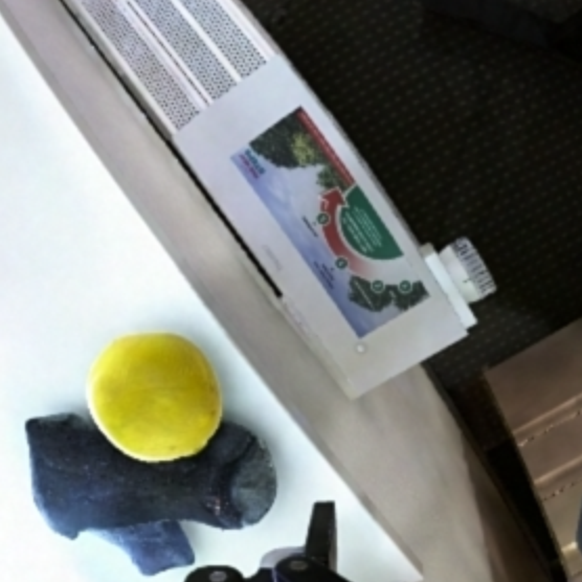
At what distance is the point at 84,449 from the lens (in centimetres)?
27.6

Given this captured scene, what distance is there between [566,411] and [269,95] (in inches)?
24.49

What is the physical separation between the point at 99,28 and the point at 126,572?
1.651 feet

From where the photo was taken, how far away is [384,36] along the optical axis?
2.927 feet

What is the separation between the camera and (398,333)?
0.423 m

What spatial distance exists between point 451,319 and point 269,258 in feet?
0.563

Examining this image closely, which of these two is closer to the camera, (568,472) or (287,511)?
(287,511)

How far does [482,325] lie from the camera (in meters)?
0.990

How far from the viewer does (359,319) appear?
427 mm

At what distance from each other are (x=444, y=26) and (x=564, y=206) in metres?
0.456

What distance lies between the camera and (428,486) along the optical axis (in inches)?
19.50

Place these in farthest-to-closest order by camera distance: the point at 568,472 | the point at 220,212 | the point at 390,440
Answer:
the point at 568,472
the point at 390,440
the point at 220,212

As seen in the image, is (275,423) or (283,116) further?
(283,116)

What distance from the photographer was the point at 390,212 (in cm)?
40.0

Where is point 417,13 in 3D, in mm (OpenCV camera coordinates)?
(235, -594, 868)

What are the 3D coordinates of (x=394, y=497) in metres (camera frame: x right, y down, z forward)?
(0.093, 0.185, 0.394)

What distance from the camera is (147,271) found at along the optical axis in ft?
0.886

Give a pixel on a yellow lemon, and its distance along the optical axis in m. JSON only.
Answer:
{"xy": [139, 413], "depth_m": 0.219}
